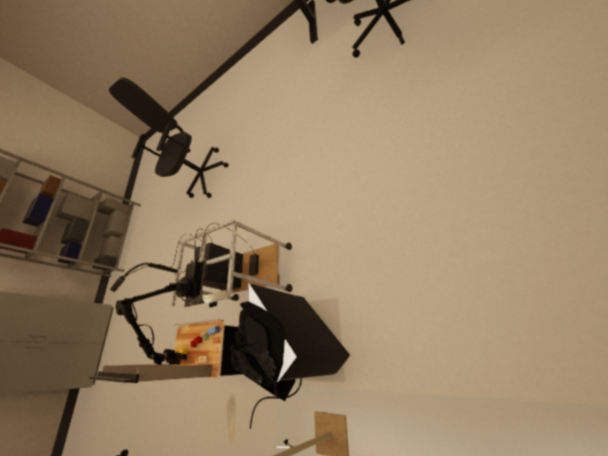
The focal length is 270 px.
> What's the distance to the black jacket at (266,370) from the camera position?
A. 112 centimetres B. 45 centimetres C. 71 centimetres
A
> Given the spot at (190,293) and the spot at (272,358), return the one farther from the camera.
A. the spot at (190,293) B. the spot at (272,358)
A
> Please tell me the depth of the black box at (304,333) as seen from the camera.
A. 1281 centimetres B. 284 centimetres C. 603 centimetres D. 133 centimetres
D
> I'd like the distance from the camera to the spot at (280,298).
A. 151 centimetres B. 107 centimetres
A
